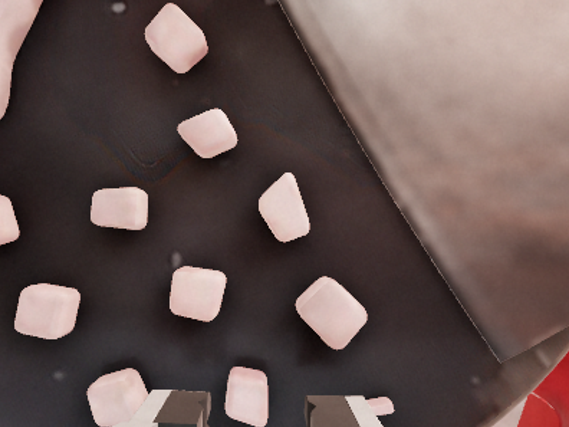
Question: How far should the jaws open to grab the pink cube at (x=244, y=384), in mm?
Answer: About 13 mm, judging by the image.

